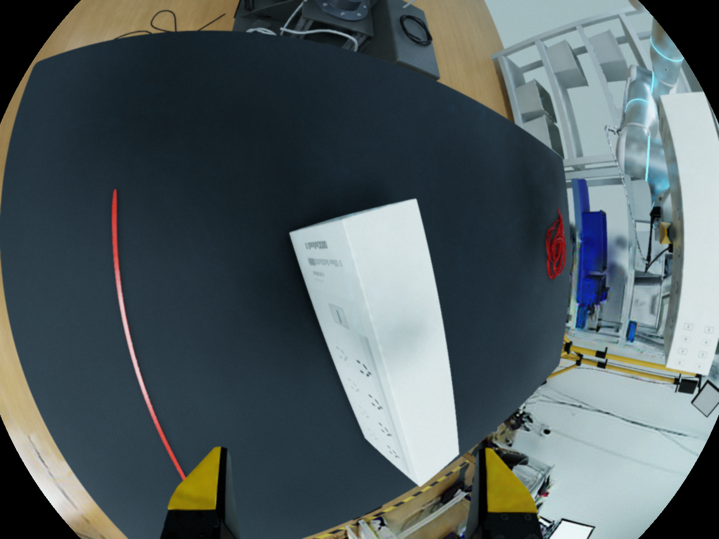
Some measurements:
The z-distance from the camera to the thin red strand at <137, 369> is 18 cm.
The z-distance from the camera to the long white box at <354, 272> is 16 cm.
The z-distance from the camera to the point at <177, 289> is 20 cm.
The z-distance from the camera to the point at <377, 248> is 16 cm.
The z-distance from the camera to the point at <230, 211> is 22 cm.
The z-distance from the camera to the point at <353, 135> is 27 cm.
